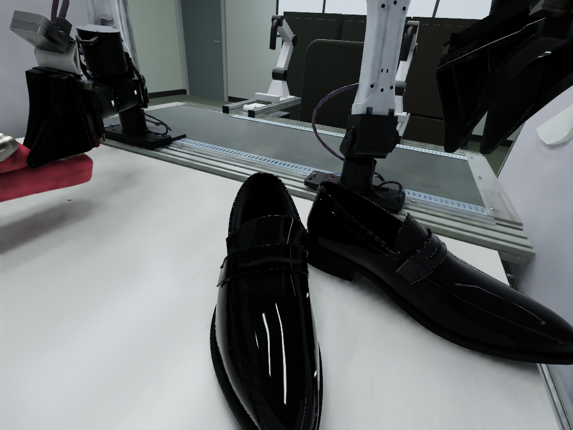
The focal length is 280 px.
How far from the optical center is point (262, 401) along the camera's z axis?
0.620ft

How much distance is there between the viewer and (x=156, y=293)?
32.3cm

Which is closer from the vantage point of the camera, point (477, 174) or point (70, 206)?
point (70, 206)

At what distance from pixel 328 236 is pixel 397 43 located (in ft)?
1.090

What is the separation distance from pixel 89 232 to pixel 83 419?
0.274m

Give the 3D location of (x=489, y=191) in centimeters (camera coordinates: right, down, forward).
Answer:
(46.6, -5.3, 64.1)

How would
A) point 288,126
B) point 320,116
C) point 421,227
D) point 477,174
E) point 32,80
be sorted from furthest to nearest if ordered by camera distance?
point 320,116
point 288,126
point 477,174
point 32,80
point 421,227

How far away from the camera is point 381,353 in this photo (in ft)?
0.916

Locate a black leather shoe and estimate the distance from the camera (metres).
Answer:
[365, 241], 0.321 metres

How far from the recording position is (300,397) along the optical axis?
19.0 centimetres

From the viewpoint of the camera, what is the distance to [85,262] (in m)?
0.358

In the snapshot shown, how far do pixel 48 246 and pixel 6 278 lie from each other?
63mm

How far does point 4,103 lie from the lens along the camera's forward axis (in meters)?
0.745

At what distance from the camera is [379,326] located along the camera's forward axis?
30.7 cm

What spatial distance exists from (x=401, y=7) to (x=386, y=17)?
1.02 inches

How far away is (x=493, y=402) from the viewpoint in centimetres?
24.7

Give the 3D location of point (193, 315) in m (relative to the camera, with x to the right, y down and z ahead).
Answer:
(-0.100, 0.108, 0.301)

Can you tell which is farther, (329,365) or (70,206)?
(70,206)
